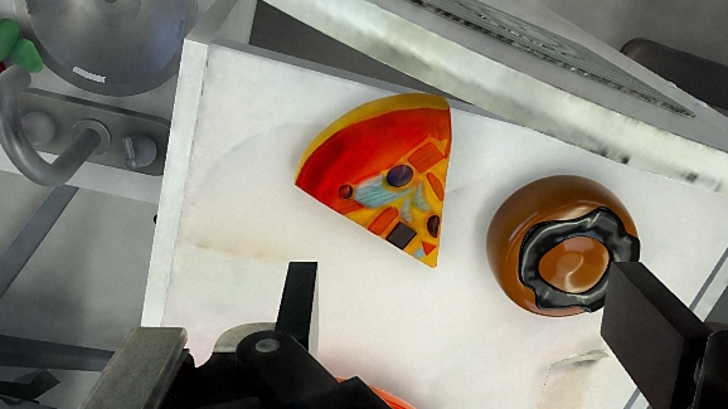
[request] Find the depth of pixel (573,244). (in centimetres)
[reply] Around 25.6 cm.
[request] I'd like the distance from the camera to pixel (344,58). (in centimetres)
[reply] Around 48.7 cm.
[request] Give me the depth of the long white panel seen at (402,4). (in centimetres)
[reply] Around 22.1 cm.
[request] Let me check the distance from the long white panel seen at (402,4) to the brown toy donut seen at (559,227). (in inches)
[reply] Around 4.0 in.
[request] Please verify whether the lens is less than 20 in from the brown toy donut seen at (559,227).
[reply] Yes.
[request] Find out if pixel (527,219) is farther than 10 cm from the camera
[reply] Yes.
